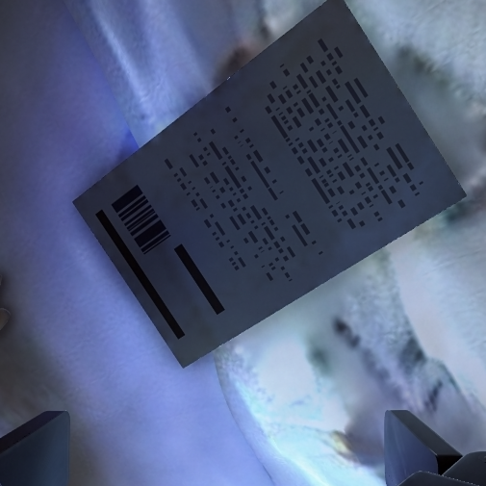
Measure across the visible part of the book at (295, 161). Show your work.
Real span ~ 19.5 cm
Edge pixels: (119, 273), (403, 94)
Span in the image = sqrt((403 - 119)**2 + (273 - 94)**2) = 336 px
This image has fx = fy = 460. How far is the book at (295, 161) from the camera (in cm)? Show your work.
Depth = focal length * real span / span in the image = 460 * 19.5 / 336 = 26.7 cm
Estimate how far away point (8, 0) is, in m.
0.293
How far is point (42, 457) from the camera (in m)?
0.109
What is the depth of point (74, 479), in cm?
33.7
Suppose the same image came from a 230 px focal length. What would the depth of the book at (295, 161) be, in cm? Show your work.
Depth = focal length * real span / span in the image = 230 * 19.5 / 336 = 13.3 cm
